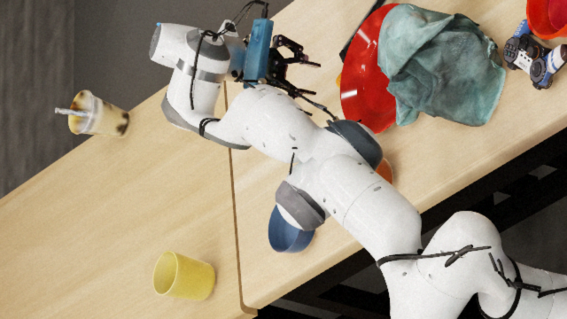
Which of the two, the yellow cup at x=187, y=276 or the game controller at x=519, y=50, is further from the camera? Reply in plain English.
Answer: Between the yellow cup at x=187, y=276 and the game controller at x=519, y=50, the more distant from the lens is the yellow cup.
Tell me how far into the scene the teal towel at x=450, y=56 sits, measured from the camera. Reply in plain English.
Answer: In camera coordinates, the teal towel at x=450, y=56 has a depth of 4.07 m.
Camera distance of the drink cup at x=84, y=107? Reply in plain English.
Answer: The drink cup at x=84, y=107 sits 5.09 m from the camera.
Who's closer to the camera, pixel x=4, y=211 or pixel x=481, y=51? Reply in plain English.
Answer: In the comparison between pixel x=4, y=211 and pixel x=481, y=51, the closer to the camera is pixel x=481, y=51.
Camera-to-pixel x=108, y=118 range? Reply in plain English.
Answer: The depth of pixel x=108, y=118 is 5.10 m.
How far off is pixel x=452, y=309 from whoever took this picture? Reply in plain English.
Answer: The distance between the camera and pixel x=452, y=309 comes out to 3.75 m.
